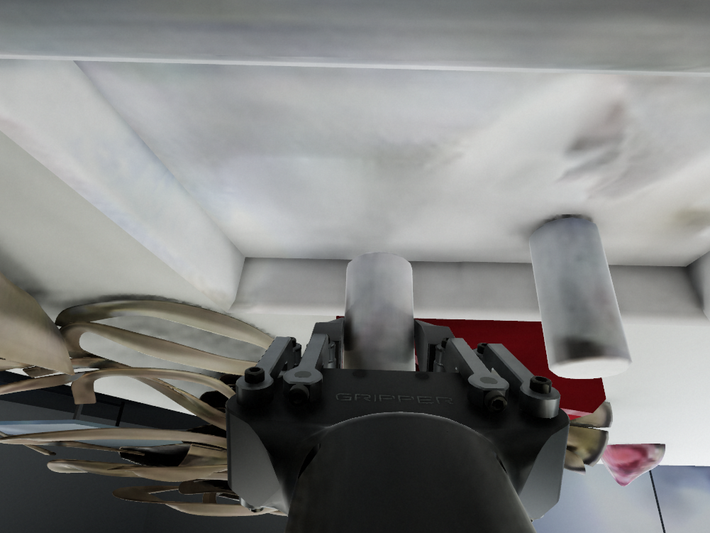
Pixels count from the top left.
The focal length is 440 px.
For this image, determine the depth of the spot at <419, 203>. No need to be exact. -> 23 cm.
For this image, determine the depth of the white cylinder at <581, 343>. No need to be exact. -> 20 cm.
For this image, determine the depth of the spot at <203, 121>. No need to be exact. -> 18 cm.
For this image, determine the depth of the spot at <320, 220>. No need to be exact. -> 25 cm.
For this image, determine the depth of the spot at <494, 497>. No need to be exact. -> 7 cm.
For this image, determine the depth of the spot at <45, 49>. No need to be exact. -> 12 cm.
